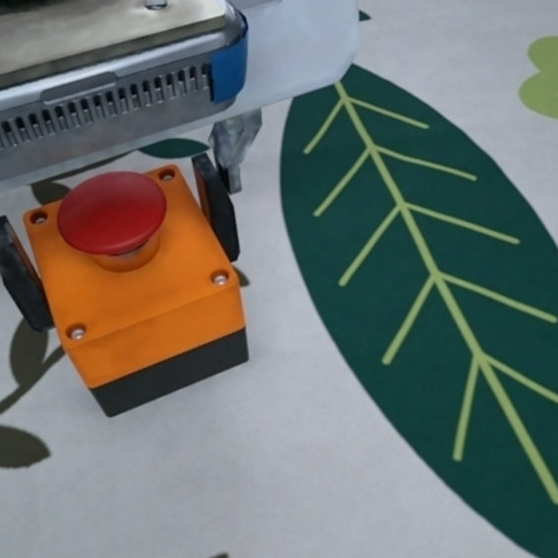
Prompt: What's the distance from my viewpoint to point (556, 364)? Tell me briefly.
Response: Point (556, 364) is at a depth of 0.343m.

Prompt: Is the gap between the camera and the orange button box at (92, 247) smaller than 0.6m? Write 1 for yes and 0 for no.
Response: 1

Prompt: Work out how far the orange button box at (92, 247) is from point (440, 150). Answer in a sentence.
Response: Point (440, 150) lies at a distance from the orange button box at (92, 247) of about 0.272m.

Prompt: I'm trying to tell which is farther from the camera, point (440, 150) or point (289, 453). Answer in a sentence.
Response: Out of point (440, 150) and point (289, 453), the one further from the camera is point (440, 150).

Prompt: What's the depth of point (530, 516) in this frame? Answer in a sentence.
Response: Relative to the camera, point (530, 516) sits at a depth of 0.298m.

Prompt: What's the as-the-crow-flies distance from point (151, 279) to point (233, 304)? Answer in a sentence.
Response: The actual distance between point (151, 279) and point (233, 304) is close to 0.034m.

